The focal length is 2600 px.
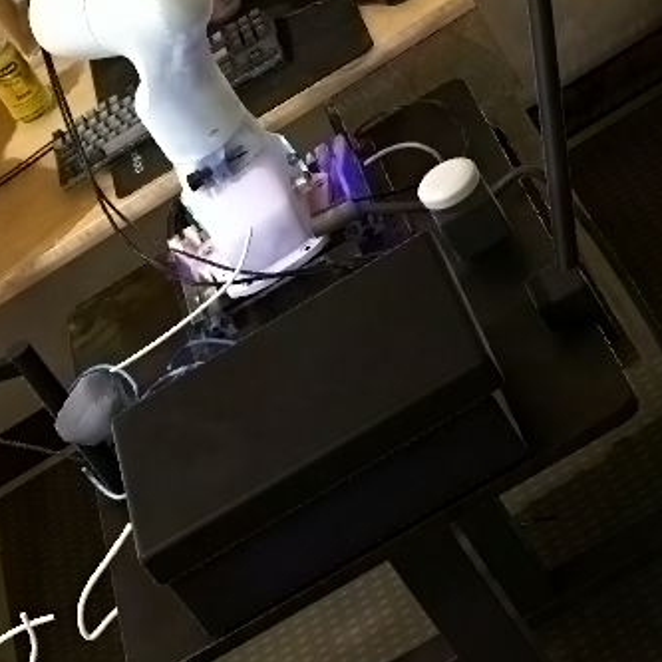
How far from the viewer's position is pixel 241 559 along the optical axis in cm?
264.0

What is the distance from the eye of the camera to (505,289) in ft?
9.494

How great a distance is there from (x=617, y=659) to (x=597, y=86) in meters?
1.340

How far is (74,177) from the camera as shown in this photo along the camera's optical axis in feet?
11.704

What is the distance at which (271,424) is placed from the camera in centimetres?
265.8

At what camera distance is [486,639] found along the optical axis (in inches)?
113.49

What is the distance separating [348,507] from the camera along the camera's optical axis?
2.633 meters

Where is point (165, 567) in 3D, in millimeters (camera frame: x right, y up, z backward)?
(-166, -238, -2604)

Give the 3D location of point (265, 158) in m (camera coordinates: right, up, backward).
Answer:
(-0.078, 0.205, -3.076)

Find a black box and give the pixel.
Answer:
[412,350]

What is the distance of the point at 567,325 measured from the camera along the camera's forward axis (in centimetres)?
278.0

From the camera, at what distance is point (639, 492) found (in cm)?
371.5

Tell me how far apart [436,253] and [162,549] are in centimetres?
43.7

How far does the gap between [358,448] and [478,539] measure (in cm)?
89.8
